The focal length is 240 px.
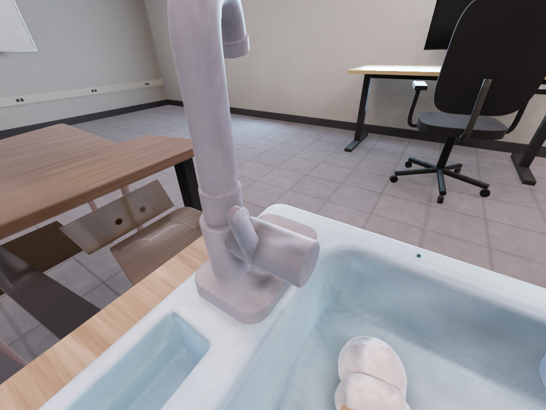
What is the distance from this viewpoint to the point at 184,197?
0.819m

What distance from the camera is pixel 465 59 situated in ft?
4.199

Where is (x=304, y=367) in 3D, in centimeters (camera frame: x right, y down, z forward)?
(2.2, 11.0, 16.5)

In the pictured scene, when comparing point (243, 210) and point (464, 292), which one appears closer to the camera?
point (243, 210)

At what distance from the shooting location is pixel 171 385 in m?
0.143

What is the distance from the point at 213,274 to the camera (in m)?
0.151

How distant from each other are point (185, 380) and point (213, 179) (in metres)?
0.094

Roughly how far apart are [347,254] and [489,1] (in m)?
1.653

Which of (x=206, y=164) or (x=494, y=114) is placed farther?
(x=494, y=114)

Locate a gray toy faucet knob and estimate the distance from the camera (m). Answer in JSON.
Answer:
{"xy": [254, 249], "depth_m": 0.117}

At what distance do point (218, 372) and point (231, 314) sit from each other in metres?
0.028

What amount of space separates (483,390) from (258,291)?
15.7 cm

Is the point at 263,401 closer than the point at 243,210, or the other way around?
the point at 243,210

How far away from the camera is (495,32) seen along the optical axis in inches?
46.41

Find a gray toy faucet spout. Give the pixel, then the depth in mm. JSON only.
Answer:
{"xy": [208, 112], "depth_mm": 98}

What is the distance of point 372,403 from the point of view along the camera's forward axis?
11.9cm

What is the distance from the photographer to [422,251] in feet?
0.590

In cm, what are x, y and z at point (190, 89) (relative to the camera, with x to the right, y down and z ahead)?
(-3.2, -4.4, 9.3)

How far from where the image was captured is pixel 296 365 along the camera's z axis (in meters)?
0.163
